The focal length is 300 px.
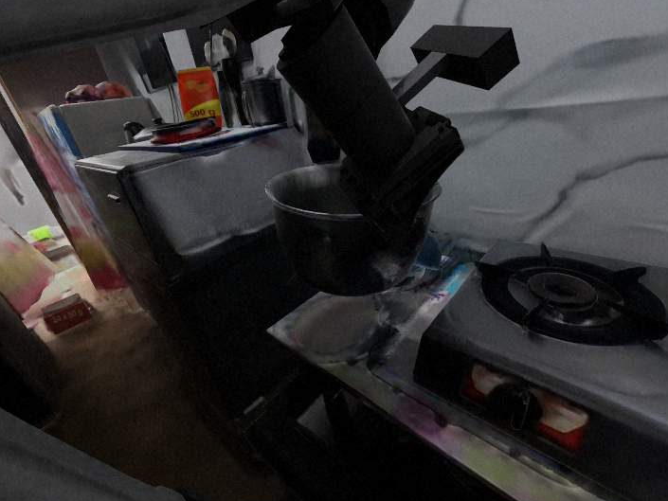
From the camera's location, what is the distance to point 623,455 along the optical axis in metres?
0.290

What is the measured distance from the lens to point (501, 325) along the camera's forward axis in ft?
1.368

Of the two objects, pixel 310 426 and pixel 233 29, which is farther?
pixel 233 29

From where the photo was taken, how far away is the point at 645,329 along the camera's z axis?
0.365m

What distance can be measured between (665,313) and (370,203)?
1.422ft

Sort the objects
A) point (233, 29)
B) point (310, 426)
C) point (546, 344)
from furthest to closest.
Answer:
1. point (233, 29)
2. point (310, 426)
3. point (546, 344)

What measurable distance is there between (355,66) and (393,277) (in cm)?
23.2

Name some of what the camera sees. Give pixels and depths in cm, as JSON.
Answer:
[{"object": "lidded metal container", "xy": [263, 107], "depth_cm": 84.6}, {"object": "stove pan support", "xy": [647, 305], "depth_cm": 40.6}, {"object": "board", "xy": [214, 141], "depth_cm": 74.2}]

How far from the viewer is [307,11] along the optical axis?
16.7cm

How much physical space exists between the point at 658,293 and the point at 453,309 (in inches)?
11.00

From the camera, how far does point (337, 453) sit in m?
0.660

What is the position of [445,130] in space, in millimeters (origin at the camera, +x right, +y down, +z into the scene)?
(86, -94, 237)

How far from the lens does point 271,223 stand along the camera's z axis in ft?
2.919

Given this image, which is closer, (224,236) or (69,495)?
(69,495)

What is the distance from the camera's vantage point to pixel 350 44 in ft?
0.620

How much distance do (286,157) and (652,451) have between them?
87.5 centimetres

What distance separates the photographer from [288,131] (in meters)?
0.884

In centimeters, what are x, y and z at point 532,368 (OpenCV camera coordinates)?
(22.8, 13.7, 35.1)
